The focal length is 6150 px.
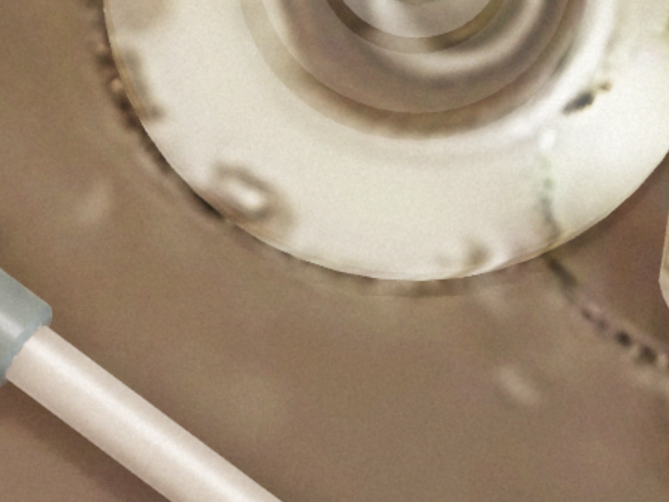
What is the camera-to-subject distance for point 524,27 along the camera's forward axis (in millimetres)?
620

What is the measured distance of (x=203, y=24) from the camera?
622mm

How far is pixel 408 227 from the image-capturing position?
24.34 inches

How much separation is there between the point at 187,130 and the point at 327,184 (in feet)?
0.050

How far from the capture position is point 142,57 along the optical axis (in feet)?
2.039

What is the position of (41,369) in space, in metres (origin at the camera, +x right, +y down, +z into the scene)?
(-0.029, 0.012, 0.609)

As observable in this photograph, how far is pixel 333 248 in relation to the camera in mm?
618

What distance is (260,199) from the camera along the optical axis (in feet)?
2.029

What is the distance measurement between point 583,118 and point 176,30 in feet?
0.138

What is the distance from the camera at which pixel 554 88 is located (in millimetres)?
622

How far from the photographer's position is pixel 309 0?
2.033 feet

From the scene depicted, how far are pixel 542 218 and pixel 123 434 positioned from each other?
0.048 meters

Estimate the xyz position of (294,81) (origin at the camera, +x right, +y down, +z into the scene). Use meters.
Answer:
(-0.004, -0.017, 0.620)

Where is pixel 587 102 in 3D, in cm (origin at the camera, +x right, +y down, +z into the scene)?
(2.6, -1.5, 62.2)

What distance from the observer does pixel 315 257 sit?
619 mm
